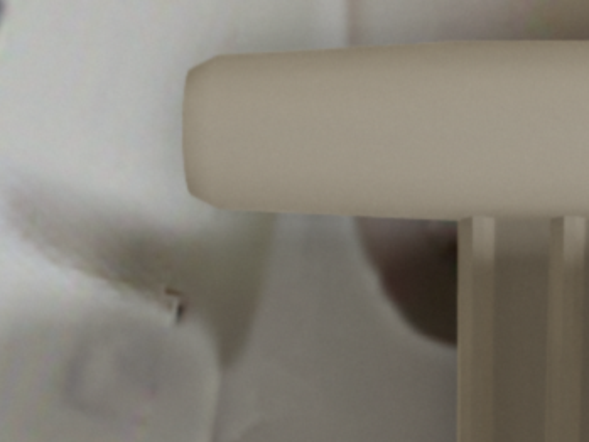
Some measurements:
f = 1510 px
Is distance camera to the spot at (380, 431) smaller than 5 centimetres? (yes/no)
no
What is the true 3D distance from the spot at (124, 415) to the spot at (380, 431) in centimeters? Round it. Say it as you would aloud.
two centimetres
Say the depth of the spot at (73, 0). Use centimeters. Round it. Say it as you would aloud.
eleven centimetres
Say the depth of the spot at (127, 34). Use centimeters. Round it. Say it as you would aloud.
eleven centimetres
